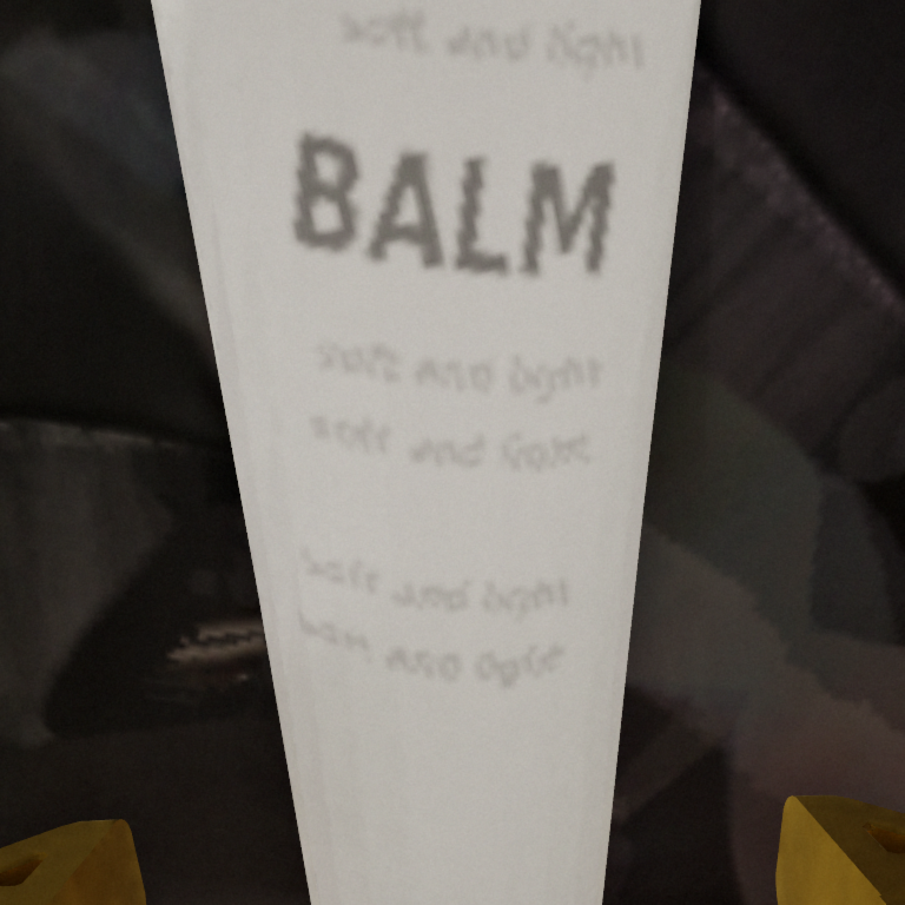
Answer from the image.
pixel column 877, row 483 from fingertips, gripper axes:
Right: 4.1 cm, up: 3.3 cm, forward: 1.2 cm.
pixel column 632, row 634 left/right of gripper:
Right.
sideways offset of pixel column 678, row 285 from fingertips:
Right: 1.9 cm.
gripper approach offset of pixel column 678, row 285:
1.2 cm.
